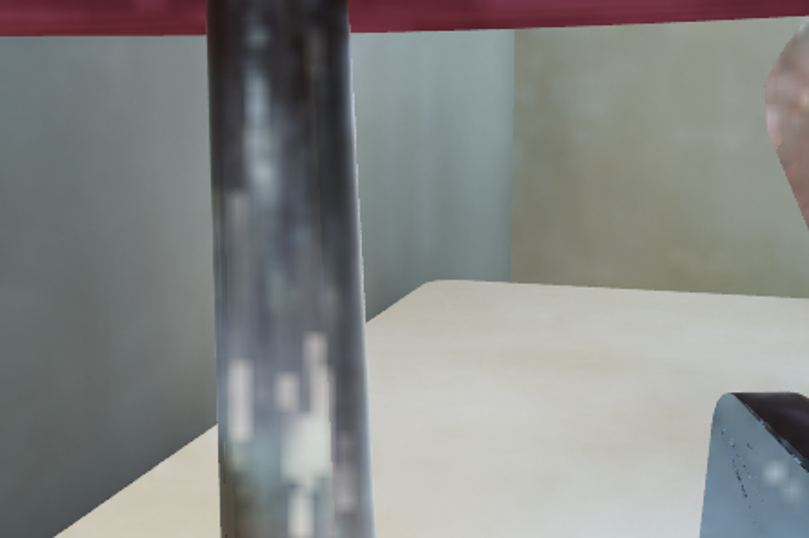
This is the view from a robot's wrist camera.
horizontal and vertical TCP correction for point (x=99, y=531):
left: 9 centimeters, down: 15 centimeters
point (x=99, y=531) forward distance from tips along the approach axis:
26 centimeters
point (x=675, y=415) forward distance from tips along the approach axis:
38 centimeters
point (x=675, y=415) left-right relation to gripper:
right
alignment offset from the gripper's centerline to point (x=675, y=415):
right: 16 centimeters, down: 15 centimeters
